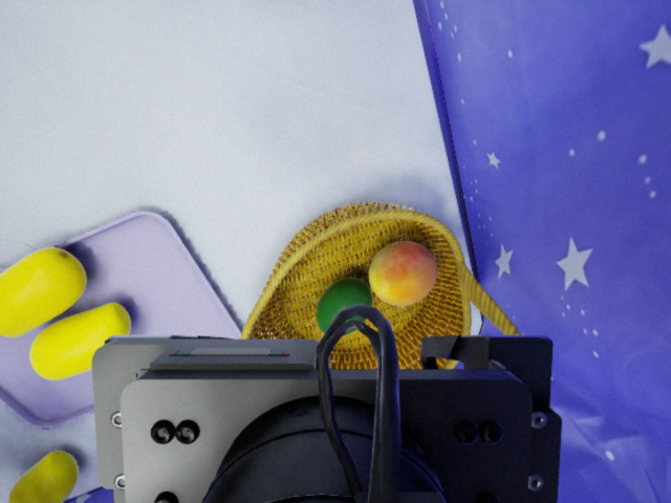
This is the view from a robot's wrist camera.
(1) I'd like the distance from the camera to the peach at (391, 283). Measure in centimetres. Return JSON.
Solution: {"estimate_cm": 37.4}
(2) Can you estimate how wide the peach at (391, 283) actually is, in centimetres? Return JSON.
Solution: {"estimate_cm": 7.2}
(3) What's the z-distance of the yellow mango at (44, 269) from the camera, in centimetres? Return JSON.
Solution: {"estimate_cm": 34.2}
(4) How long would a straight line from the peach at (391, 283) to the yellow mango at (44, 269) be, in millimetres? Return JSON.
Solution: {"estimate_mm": 333}
